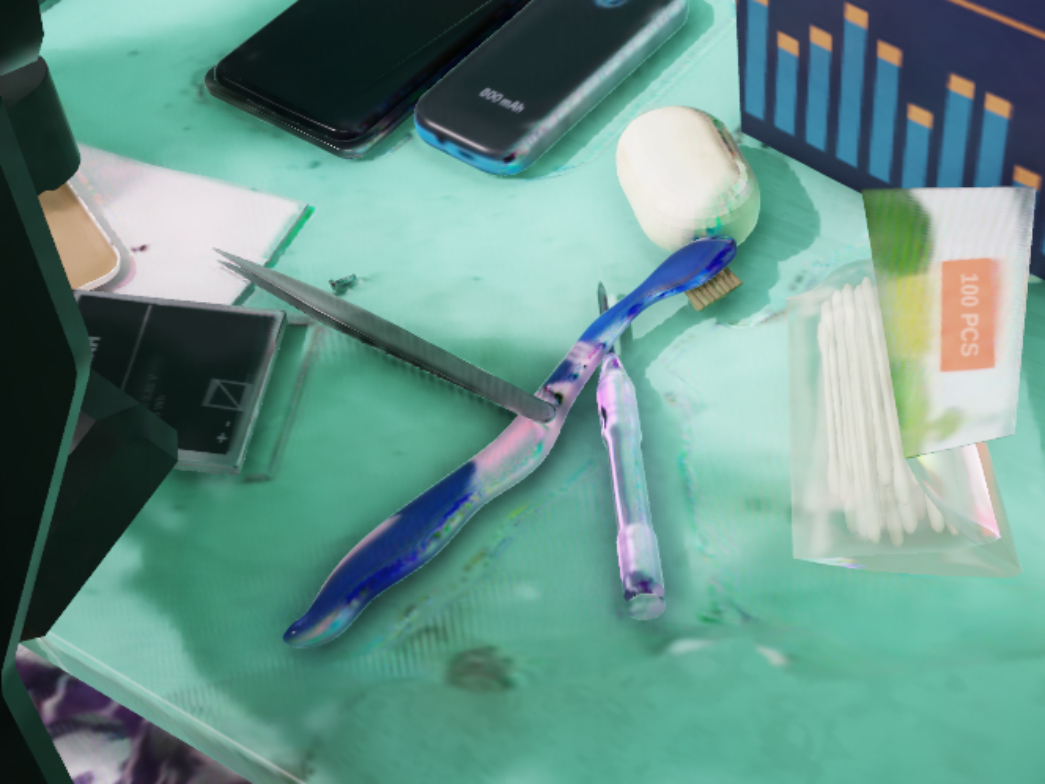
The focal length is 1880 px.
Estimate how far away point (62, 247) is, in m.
0.631
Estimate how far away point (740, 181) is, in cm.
61.0
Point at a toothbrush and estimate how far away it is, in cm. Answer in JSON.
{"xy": [332, 611], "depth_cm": 52.1}
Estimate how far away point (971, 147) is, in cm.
59.1
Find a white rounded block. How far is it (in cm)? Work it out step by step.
Pixel: (697, 186)
Edge pixels: (632, 208), (742, 153)
Size in the image = sqrt((742 - 632)**2 + (208 - 153)**2) = 123 px
True size ~ 4.1 cm
Distance = focal length * true size / size in the image = 1880 * 4.1 / 123 = 62.7 cm
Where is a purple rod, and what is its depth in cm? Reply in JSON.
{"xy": [620, 438], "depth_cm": 55.7}
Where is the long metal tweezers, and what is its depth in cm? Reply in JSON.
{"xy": [450, 370], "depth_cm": 57.5}
